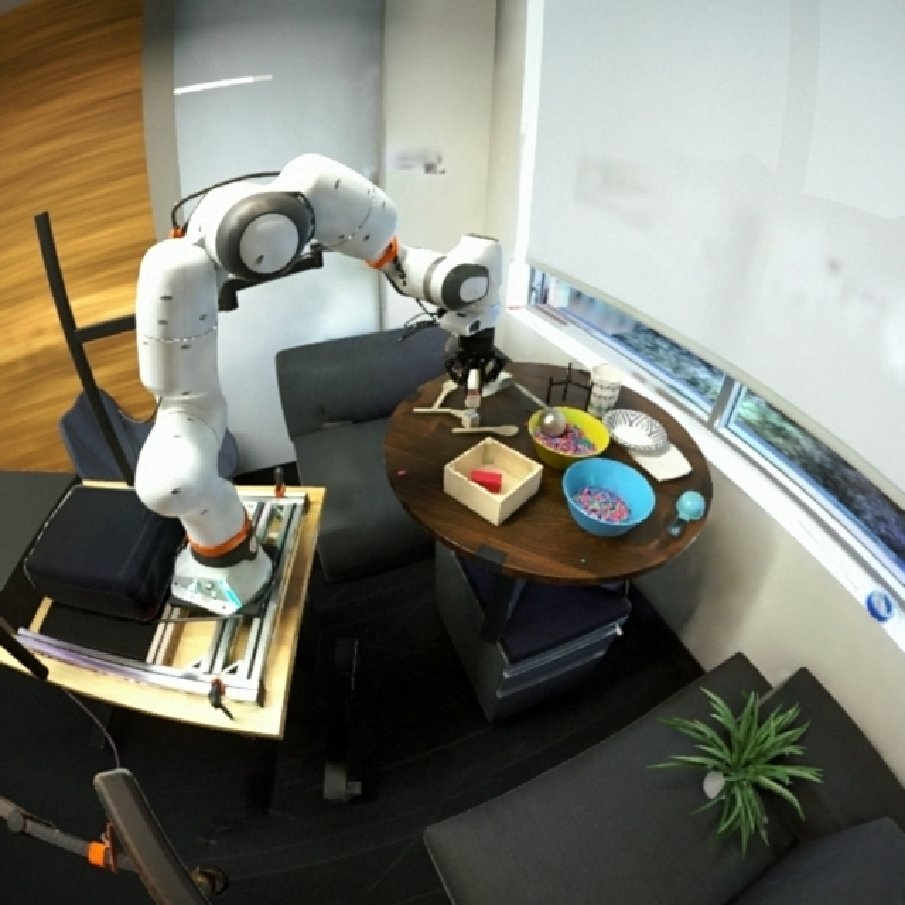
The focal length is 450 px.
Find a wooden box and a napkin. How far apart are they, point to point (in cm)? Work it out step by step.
Wooden box: pixel (522, 475), depth ≈ 87.8 cm
Napkin: pixel (659, 464), depth ≈ 93.6 cm
Offset across the image ≈ 32.8 cm
Depth offset = 93.6 - 87.8 = 5.8 cm
Straight-line distance = sqrt(offset across the image^2 + depth offset^2) = sqrt(32.8^2 + 5.8^2) = 33.3 cm
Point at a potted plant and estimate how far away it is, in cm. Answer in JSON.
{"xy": [747, 737], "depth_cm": 78.8}
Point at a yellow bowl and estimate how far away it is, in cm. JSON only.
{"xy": [601, 440], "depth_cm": 93.2}
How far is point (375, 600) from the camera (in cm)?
183.6
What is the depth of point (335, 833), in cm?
105.2
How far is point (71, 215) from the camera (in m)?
1.272
